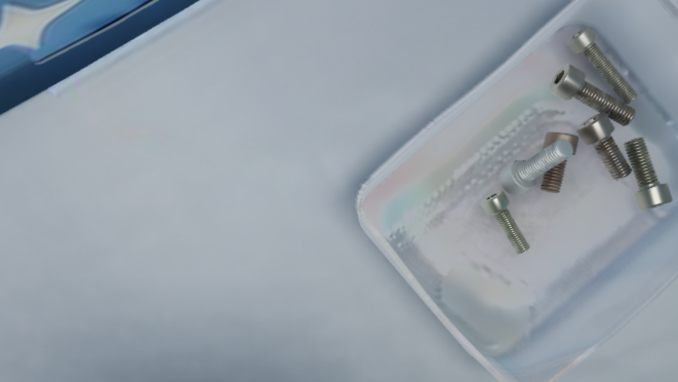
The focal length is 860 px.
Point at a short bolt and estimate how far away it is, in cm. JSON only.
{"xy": [612, 160], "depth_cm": 35.3}
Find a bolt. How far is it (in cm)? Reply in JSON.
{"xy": [567, 85], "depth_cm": 34.8}
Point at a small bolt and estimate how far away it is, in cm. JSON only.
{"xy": [521, 245], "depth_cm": 35.7}
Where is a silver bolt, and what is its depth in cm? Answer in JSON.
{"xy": [640, 156], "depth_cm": 35.3}
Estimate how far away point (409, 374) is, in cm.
36.7
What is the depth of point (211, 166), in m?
0.364
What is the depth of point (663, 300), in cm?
36.6
